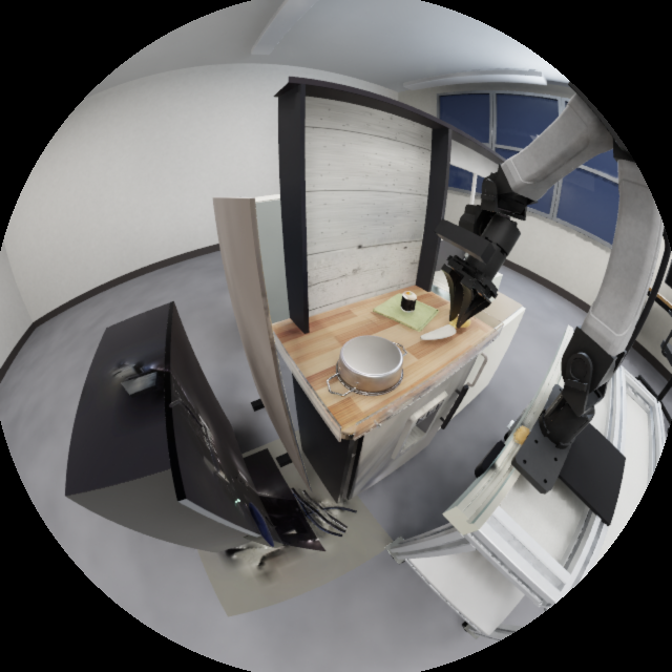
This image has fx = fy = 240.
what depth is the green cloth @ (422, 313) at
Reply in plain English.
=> 45.9cm.
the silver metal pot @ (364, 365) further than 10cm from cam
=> yes
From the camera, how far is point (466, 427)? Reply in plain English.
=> It's roughly 79.4cm from the lens.
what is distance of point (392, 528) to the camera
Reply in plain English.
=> I'd say 52.4cm.
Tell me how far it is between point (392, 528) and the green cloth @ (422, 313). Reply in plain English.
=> Approximately 61.2cm.
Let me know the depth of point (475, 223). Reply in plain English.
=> Maybe 33.5cm.
